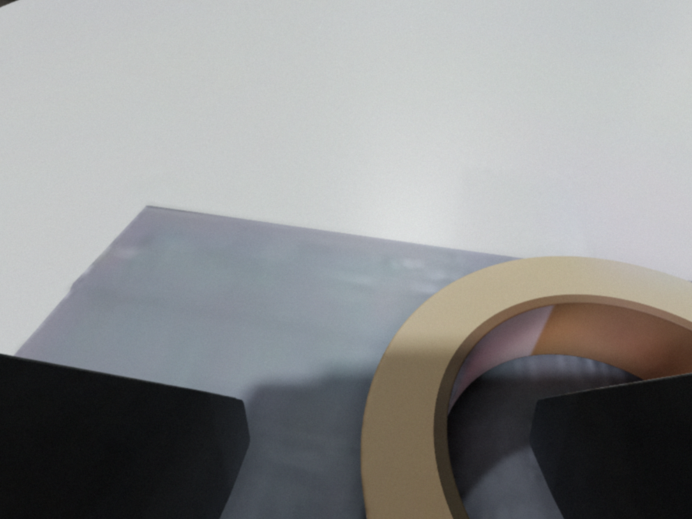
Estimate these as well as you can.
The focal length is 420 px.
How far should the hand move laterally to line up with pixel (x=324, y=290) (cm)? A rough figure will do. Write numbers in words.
Two centimetres left

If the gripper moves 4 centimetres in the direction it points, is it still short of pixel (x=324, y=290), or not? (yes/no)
Yes

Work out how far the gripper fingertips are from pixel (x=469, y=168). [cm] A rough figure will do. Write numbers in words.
Fourteen centimetres

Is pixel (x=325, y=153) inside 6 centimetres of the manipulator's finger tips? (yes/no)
No

